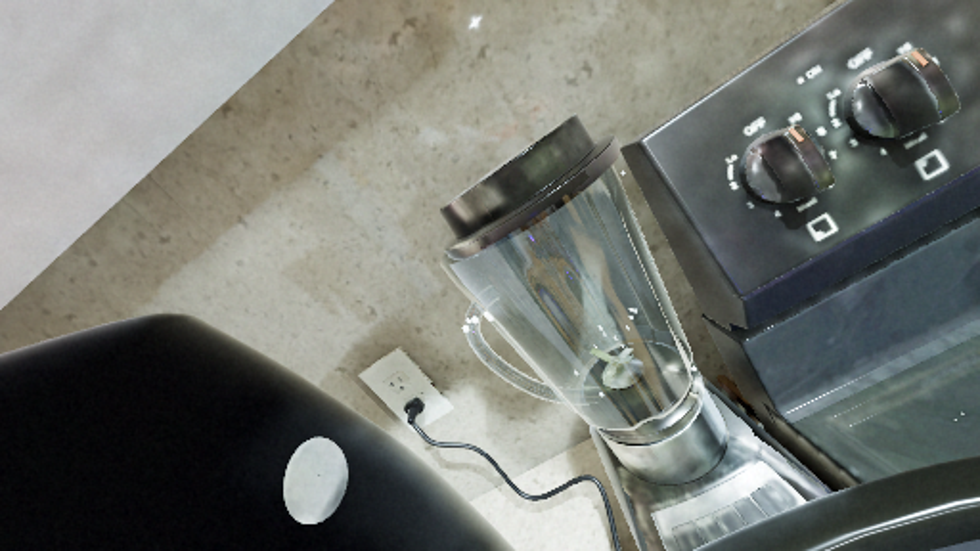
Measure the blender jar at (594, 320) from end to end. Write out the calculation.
Actual span: about 14.4 cm
Edges: (487, 365), (665, 291)
Span in pixels = sqrt((665 - 487)^2 + (365 - 291)^2) = 193 px
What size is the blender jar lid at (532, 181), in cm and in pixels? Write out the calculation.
Actual span: about 13.6 cm
Edges: (450, 237), (602, 136)
Span in pixels = sqrt((602 - 450)^2 + (237 - 136)^2) = 182 px
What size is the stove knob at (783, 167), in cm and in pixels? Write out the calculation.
Actual span: about 4.8 cm
Edges: (769, 133), (796, 200)
Span in pixels = sqrt((796 - 769)^2 + (200 - 133)^2) = 72 px
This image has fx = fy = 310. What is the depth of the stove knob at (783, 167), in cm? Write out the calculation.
Distance from the camera = focal length * actual span / span in pixels = 310 * 4.8 / 72 = 20.7 cm
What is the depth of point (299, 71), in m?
0.30
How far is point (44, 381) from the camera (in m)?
0.06
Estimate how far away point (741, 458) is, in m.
0.24
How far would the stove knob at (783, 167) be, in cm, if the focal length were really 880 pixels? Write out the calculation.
Distance from the camera = focal length * actual span / span in pixels = 880 * 4.8 / 72 = 58.7 cm
